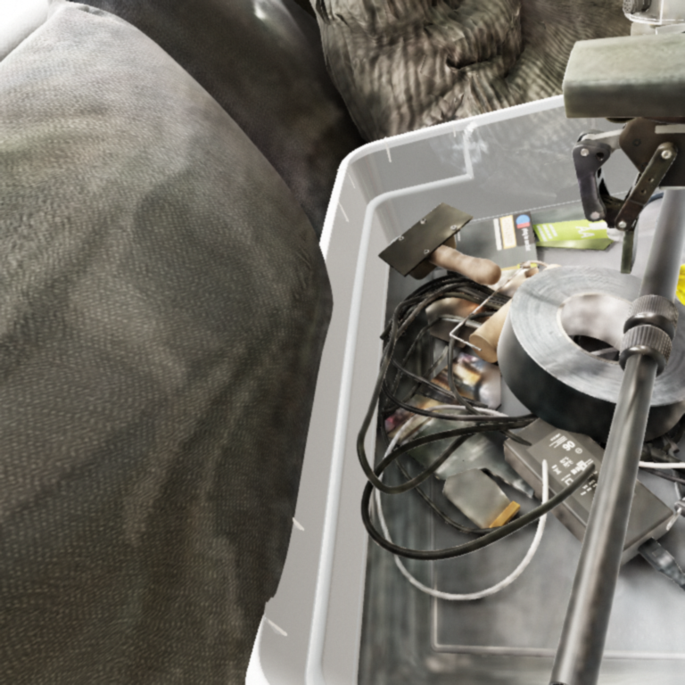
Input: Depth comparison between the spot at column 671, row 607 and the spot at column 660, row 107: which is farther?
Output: The spot at column 671, row 607.
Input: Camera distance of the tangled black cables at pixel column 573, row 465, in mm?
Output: 439 millimetres.
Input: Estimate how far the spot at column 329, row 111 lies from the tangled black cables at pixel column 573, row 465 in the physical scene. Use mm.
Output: 498 millimetres.
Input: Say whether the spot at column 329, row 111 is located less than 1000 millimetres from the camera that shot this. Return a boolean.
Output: True
